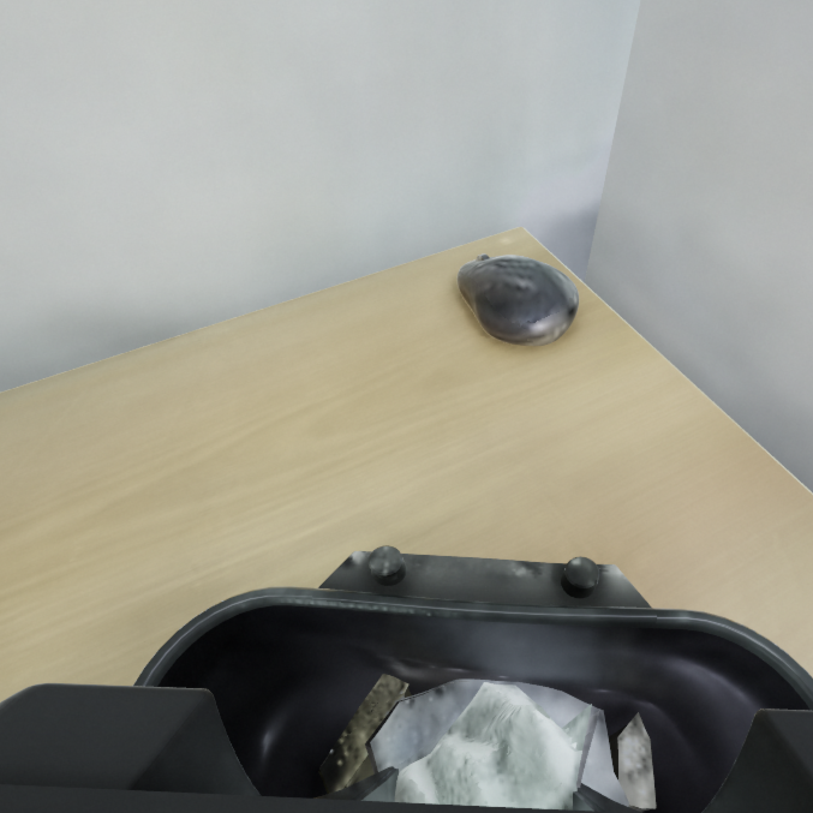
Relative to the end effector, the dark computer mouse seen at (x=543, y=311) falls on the right.
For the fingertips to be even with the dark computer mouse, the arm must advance 344 millimeters.
